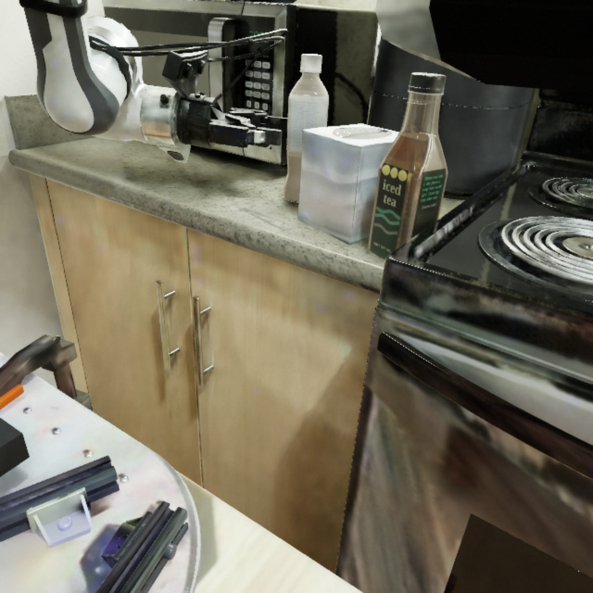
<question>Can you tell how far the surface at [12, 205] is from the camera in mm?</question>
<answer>1050 mm</answer>
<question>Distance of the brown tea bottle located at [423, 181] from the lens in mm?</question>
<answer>569 mm</answer>
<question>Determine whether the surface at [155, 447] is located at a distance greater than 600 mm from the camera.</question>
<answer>yes</answer>
